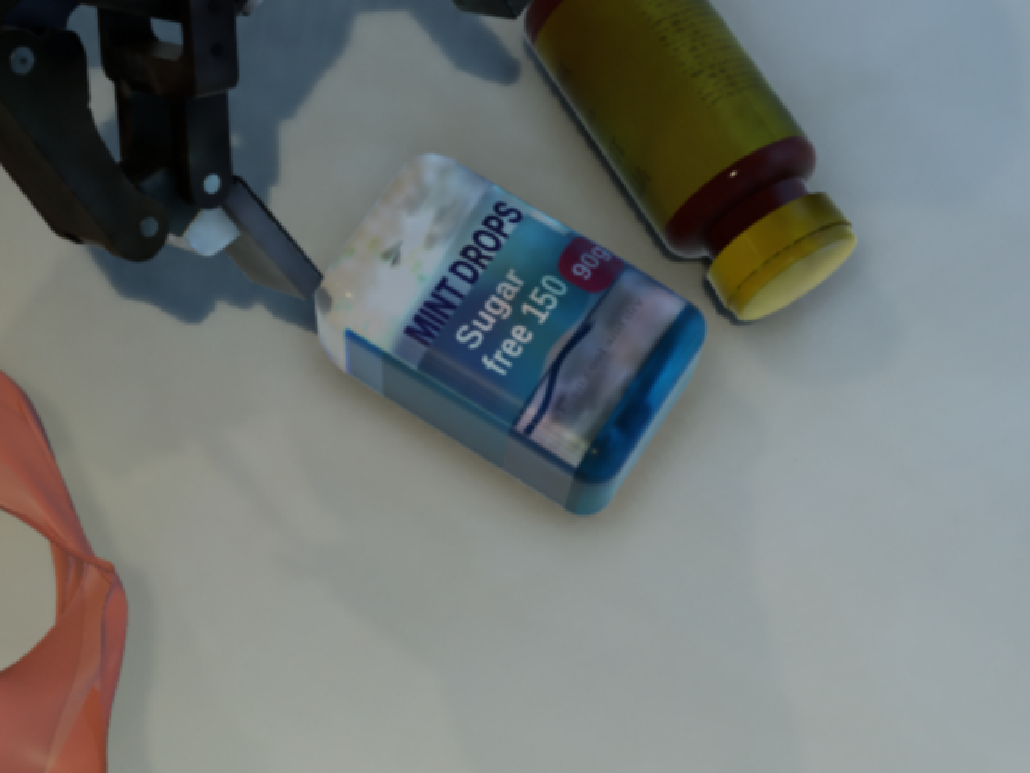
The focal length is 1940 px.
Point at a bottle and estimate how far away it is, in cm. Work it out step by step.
Pixel: (649, 35)
Edge pixels: (594, 141), (739, 39)
Span in pixels = √((739 − 594)² + (141 − 39)²) = 177 px
Actual span ≈ 4.8 cm
Distance from the camera = focal length × actual span ÷ span in pixels = 1940 × 4.8 ÷ 177 = 52.6 cm
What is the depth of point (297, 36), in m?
0.58
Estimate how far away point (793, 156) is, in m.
0.52
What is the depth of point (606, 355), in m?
0.50
